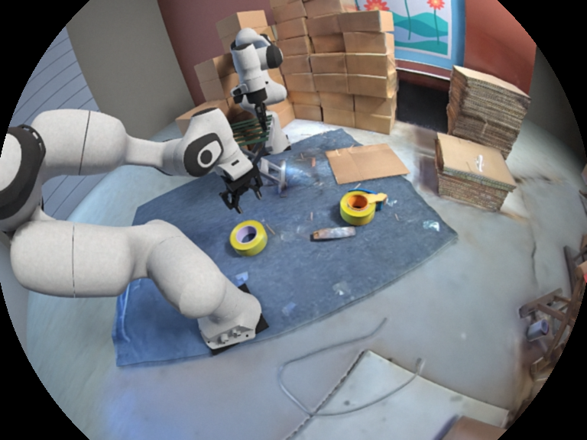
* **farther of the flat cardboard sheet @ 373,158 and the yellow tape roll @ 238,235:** the flat cardboard sheet
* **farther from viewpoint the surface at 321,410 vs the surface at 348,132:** the surface at 348,132
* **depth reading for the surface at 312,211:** 82.4 centimetres
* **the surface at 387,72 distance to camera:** 83.2 centimetres
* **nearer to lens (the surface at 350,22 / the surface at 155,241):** the surface at 155,241
